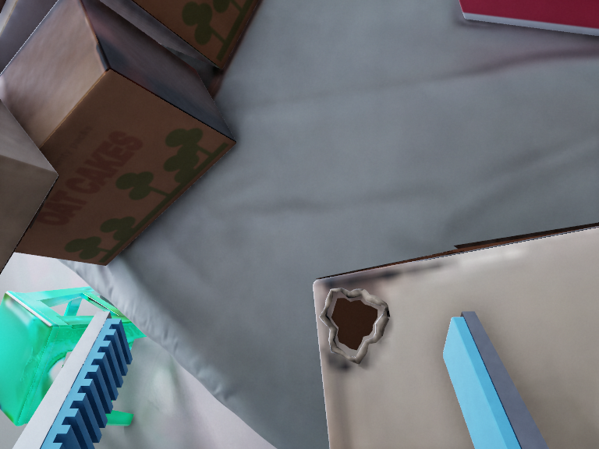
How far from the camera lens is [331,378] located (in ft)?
0.548

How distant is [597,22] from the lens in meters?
0.322

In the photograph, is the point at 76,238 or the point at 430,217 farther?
the point at 76,238

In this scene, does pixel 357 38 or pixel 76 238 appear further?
pixel 76 238

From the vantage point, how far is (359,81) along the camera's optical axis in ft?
1.430

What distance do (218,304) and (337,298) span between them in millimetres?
313

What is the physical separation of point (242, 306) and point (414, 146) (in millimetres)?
225

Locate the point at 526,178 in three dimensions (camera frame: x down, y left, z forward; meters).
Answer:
(-0.035, -0.172, 0.342)

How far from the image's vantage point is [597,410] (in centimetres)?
12.6

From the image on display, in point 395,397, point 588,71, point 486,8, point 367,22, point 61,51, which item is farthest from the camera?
point 367,22

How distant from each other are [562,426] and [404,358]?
0.159 ft

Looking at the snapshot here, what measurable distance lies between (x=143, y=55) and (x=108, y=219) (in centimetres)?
17.9

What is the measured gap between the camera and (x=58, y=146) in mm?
392

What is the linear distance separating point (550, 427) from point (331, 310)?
0.078 m

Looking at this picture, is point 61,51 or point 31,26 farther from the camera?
point 31,26

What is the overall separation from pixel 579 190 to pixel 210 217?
34.4cm

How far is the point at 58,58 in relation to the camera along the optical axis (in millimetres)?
401

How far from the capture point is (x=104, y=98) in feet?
1.234

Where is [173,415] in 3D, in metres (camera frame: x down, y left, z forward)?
(0.469, 0.309, 1.106)

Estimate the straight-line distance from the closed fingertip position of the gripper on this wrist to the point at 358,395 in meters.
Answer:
0.050

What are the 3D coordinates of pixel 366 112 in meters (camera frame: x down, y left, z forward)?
(-0.105, -0.063, 0.425)

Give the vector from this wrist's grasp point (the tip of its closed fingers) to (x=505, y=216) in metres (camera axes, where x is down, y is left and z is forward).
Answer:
(-0.038, -0.161, 0.216)

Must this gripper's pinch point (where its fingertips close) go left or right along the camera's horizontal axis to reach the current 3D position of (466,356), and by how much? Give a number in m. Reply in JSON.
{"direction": "right", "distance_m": 0.046}

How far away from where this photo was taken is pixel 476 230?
0.353m

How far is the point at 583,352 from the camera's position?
130 mm

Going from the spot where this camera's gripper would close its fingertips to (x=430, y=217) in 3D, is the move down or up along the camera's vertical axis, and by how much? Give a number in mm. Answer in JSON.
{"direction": "up", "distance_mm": 37}

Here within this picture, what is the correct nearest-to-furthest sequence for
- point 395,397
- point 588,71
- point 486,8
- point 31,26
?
point 395,397, point 588,71, point 486,8, point 31,26
